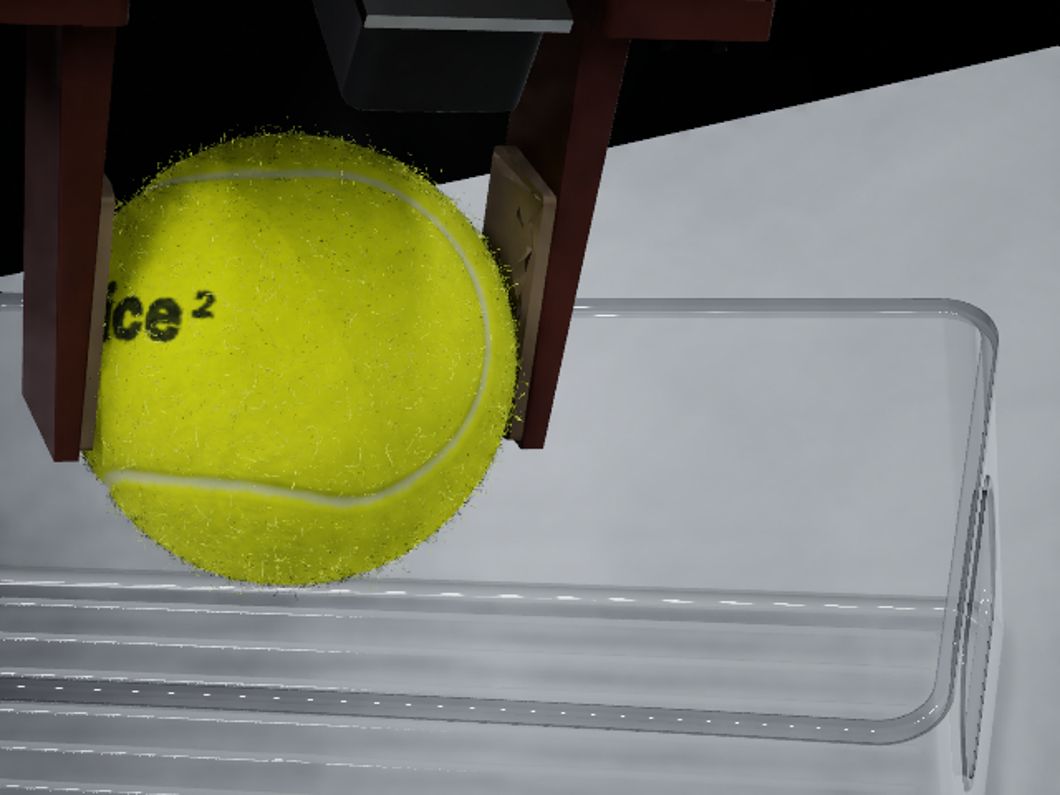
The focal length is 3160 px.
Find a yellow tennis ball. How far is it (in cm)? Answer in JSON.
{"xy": [295, 298], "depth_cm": 43.0}
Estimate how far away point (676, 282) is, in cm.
67.1
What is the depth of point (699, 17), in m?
0.440
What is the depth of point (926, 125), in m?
0.699
